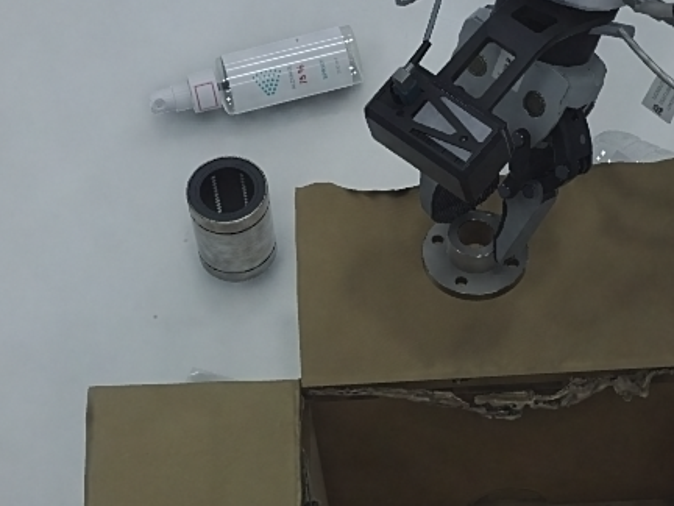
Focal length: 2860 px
Prompt: Give me the range from the camera to pixel (617,121). Answer in a sentence.
Response: Seen from the camera, pixel (617,121) lies at a depth of 1.88 m.

Prompt: The metal cylinder linear bearing @ (217,195) closer than 0.9 m to the lens? True or false?
Response: False

Prompt: Please compute the straight-line distance between the spray bottle @ (334,61) and the metal cylinder linear bearing @ (217,195). Answer in a sentence.
Response: The distance of the spray bottle @ (334,61) from the metal cylinder linear bearing @ (217,195) is about 0.13 m.

Prompt: Estimate the camera's range to the spray bottle @ (334,61). Answer in a sentence.
Response: The spray bottle @ (334,61) lies at roughly 1.88 m from the camera.

Prompt: Which is further into the scene, pixel (476,100) or pixel (195,172)? Answer in a sentence.
Response: Looking at pixel (476,100) and pixel (195,172), the one further back is pixel (195,172).

